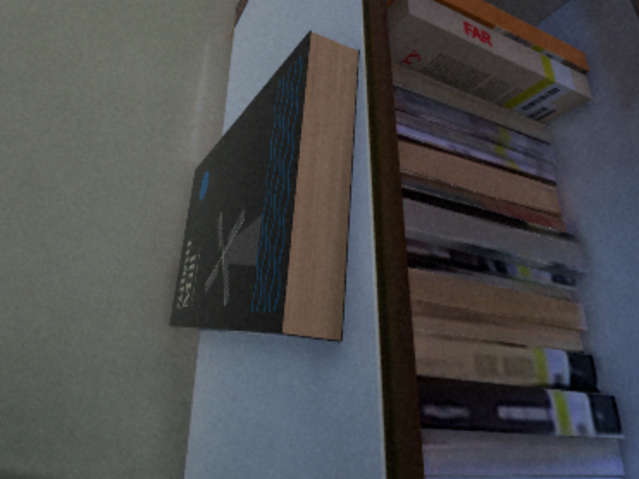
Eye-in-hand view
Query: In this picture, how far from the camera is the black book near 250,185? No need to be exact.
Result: Maybe 23 centimetres.
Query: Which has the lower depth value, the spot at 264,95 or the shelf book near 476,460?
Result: Going with the spot at 264,95.
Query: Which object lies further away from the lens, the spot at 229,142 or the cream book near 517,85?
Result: It's the cream book near 517,85.
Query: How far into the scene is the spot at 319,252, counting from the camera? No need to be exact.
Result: The depth is 18 centimetres.
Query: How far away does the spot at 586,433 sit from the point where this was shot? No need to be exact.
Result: The camera is 34 centimetres from the spot at 586,433.
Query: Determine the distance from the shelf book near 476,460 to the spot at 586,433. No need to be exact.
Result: It's about 10 centimetres.
